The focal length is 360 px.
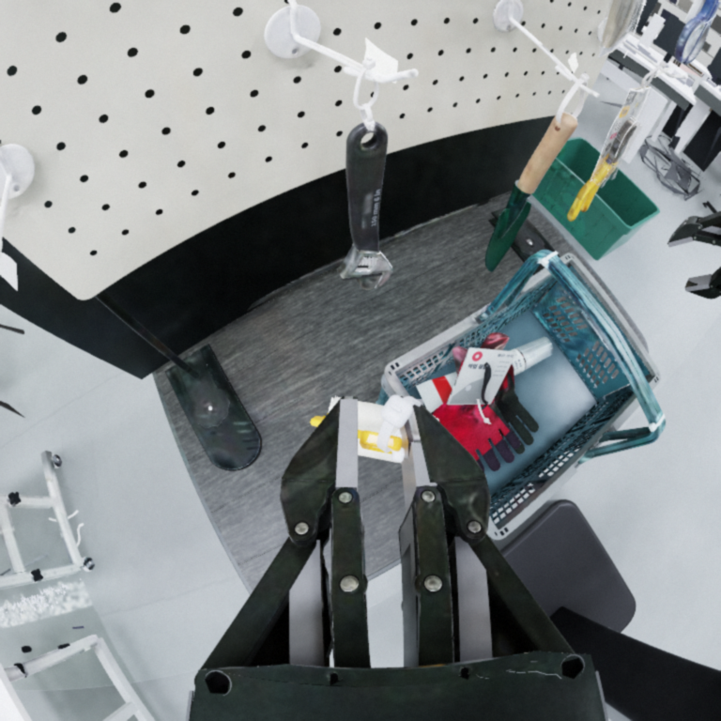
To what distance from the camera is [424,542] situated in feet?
0.271

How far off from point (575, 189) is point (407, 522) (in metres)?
1.762

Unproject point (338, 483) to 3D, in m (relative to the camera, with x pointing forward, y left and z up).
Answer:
(0.098, 0.006, -0.035)

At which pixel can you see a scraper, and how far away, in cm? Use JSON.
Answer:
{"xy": [613, 39], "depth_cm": 11.3}

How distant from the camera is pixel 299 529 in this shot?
86mm

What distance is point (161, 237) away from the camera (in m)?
0.233

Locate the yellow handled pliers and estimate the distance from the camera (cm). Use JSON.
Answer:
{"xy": [633, 100], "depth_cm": 22.6}

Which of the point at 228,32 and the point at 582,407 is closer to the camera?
the point at 228,32

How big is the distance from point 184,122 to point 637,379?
364mm

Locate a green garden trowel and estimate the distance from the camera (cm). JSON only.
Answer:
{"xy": [523, 191], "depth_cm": 27.9}

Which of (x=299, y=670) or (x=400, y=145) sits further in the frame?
(x=400, y=145)

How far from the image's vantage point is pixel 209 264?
381mm

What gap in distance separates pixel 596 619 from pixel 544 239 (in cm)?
108.4

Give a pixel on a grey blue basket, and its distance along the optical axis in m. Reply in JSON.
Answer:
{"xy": [558, 414], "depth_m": 0.466}

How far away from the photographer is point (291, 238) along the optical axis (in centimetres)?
43.1

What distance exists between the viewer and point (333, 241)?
1.598 feet

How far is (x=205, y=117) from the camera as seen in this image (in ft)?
0.555

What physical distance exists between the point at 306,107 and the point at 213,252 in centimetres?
21.6

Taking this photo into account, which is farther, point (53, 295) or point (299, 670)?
point (53, 295)

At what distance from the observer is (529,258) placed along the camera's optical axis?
0.272m

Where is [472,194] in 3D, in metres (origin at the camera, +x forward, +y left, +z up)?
(0.547, -0.190, 0.280)

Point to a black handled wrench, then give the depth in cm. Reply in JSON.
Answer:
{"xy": [367, 155], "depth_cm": 16.4}
